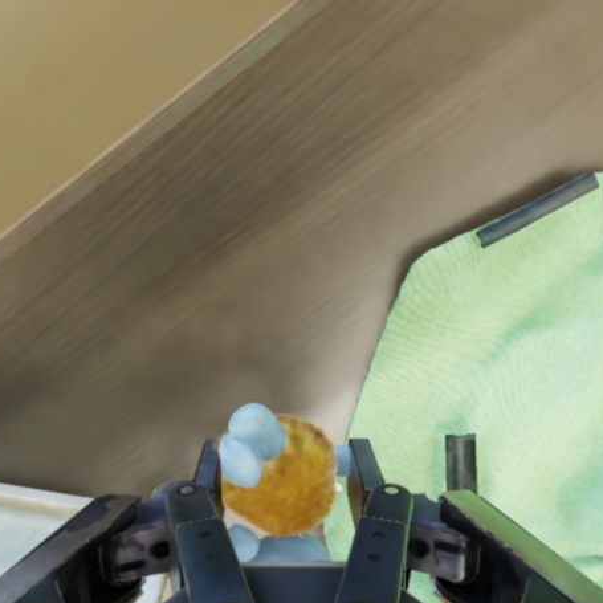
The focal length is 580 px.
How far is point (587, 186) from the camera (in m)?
0.222
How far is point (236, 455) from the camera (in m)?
0.170
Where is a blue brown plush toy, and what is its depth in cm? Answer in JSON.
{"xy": [289, 491], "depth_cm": 18.2}
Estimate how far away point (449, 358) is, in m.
0.249
